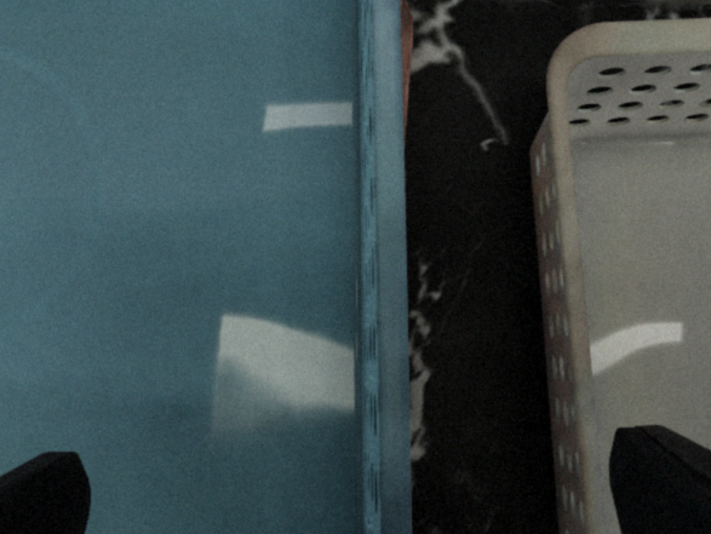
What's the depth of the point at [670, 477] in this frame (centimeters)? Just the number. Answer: 11.6
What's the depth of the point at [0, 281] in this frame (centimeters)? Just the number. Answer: 24.8
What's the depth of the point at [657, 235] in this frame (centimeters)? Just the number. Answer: 32.8
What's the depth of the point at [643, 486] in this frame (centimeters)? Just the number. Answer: 12.6
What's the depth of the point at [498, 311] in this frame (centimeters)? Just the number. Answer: 32.8
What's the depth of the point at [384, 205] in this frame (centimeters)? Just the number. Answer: 16.4
